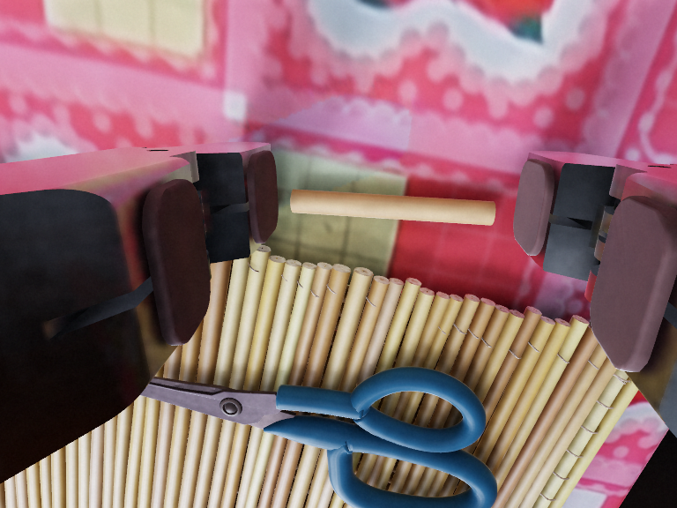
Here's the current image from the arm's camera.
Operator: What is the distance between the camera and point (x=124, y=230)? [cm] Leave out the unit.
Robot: 5.8
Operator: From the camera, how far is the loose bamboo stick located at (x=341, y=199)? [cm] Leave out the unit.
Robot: 15.3
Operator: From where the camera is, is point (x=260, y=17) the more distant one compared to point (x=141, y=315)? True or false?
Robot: True.
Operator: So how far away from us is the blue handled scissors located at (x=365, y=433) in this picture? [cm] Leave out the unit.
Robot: 17.4
